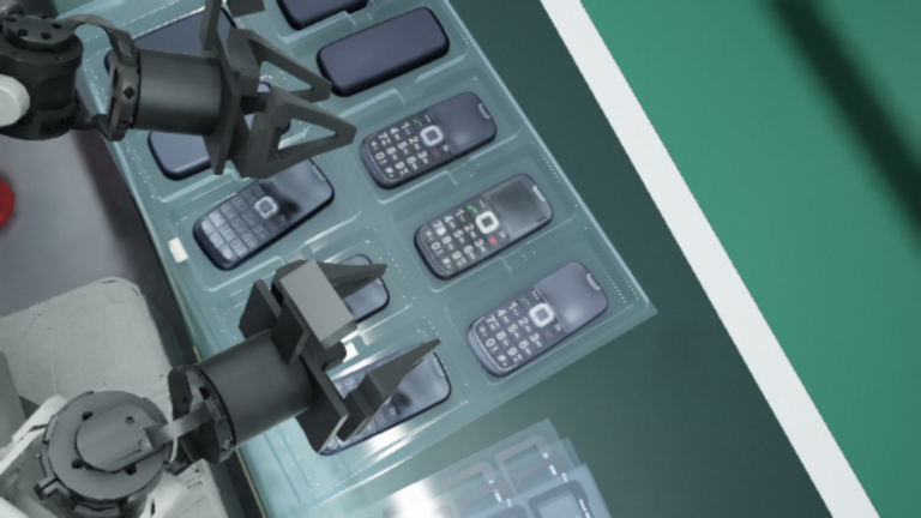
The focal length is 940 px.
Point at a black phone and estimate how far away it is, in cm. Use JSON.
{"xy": [253, 233], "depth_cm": 78.5}
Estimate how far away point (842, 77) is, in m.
0.90
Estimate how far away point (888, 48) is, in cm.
91.3
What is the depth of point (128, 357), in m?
1.27
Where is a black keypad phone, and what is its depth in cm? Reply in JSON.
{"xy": [450, 254], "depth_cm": 79.0}
